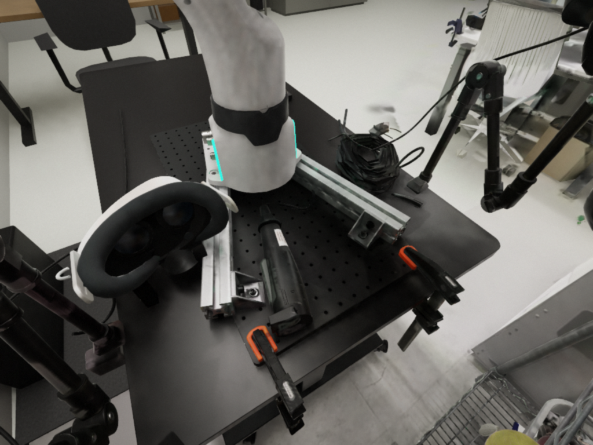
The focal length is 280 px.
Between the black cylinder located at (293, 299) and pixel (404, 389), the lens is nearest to the black cylinder located at (293, 299).
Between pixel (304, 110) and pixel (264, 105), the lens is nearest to pixel (264, 105).
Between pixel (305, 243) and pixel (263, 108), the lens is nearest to pixel (263, 108).
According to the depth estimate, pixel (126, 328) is 38.1 cm from the camera.
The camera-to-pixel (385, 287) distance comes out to 42.0 cm.
